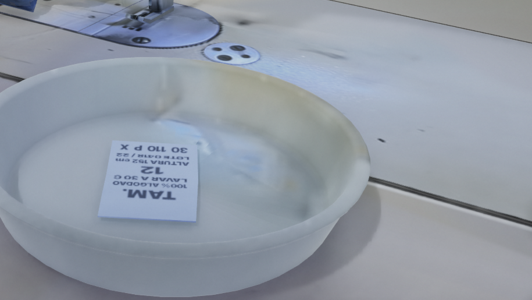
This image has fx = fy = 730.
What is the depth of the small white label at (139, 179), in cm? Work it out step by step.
Physical size ≈ 2.6 cm
Edges: (105, 178), (198, 183)
Size in pixels = √((198 - 105)² + (183 - 178)²) = 93 px
Depth = focal length · physical size / size in pixels = 730 · 2.6 / 93 = 20.4 cm
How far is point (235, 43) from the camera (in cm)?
32.6
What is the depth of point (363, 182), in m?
0.19
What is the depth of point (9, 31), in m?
0.31
